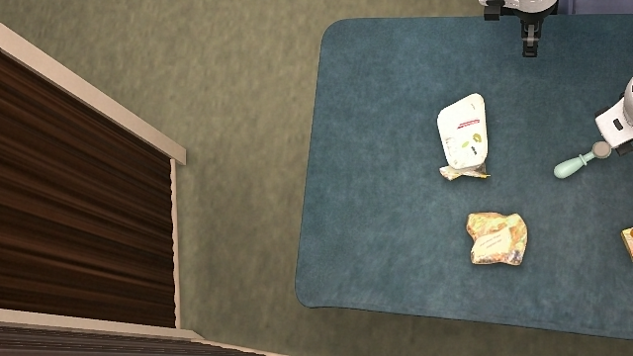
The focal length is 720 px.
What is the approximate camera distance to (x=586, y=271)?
1510mm

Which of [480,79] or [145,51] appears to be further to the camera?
[145,51]

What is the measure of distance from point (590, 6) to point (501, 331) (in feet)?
3.258

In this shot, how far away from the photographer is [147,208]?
7.514 feet

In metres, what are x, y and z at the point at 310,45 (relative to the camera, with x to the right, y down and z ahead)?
(-0.023, -0.480, 2.607)

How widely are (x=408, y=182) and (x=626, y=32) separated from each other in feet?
1.942

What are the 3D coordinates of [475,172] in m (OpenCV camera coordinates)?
(0.352, -0.012, 1.590)

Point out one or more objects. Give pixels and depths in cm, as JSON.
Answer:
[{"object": "light green toy hammer", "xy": [573, 163], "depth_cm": 153.7}]

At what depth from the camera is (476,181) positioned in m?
1.613

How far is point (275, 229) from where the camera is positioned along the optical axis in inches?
97.06

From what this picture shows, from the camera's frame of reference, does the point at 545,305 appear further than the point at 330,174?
No

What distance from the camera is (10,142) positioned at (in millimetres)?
1654

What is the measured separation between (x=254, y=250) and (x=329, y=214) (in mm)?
840

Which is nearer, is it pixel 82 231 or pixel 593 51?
pixel 593 51

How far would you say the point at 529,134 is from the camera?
1.610m

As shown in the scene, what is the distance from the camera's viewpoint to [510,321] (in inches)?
59.91

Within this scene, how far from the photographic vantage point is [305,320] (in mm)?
2362

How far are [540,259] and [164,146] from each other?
4.531ft
